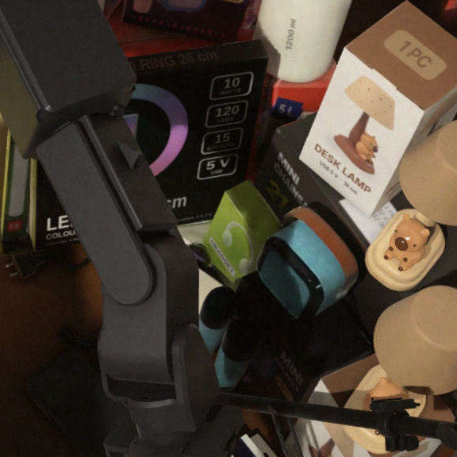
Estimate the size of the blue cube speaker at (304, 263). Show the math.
Actual span ≈ 9.4 cm
Endpoints: (277, 232), (337, 300)
Apparent span = √((337 − 277)² + (300 − 232)²) = 91 px
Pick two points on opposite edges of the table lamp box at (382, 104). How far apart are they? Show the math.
Actual span ≈ 20.5 cm
Endpoints: (326, 181), (440, 26)
Apparent span = √((440 − 326)² + (181 − 26)²) = 192 px
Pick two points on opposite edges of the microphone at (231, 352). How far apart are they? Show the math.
Actual span ≈ 3.8 cm
Endpoints: (219, 346), (250, 362)
Apparent span = √((250 − 219)² + (362 − 346)²) = 35 px
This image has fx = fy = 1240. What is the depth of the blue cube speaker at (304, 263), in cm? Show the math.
Distance = focal length × actual span / apparent span = 1240 × 9.4 / 91 = 128.1 cm
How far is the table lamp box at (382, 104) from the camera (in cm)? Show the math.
Distance = focal length × actual span / apparent span = 1240 × 20.5 / 192 = 132.4 cm
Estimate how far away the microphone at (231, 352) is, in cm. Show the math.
Distance = focal length × actual span / apparent span = 1240 × 3.8 / 35 = 134.6 cm
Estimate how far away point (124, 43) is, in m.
1.421
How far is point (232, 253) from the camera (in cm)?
143.1
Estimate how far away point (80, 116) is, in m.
0.974
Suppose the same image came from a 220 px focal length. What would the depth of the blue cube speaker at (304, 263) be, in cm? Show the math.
Distance = focal length × actual span / apparent span = 220 × 9.4 / 91 = 22.7 cm
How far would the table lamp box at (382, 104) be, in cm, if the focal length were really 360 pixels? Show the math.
Distance = focal length × actual span / apparent span = 360 × 20.5 / 192 = 38.4 cm
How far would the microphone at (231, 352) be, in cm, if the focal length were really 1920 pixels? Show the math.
Distance = focal length × actual span / apparent span = 1920 × 3.8 / 35 = 208.5 cm
